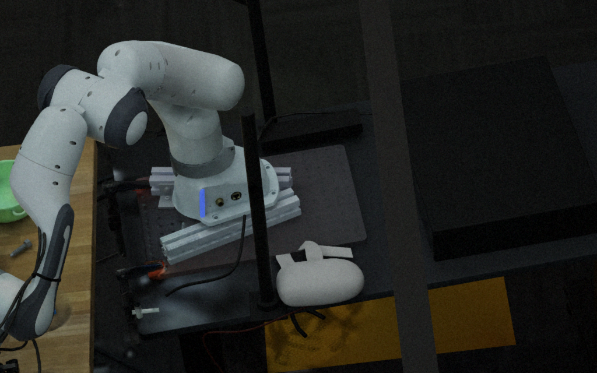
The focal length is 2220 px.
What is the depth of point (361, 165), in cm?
476.6
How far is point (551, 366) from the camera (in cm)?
530.2
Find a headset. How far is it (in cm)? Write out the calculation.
Location: (327, 287)
Endpoints: (277, 275), (360, 269)
Size in pixels = sqrt((360 - 277)^2 + (275 - 269)^2) = 83 px
Actual size: about 16.9 cm
Depth = focal length * actual size / size in pixels = 2220 * 16.9 / 83 = 452.0 cm
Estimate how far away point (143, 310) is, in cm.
402.5
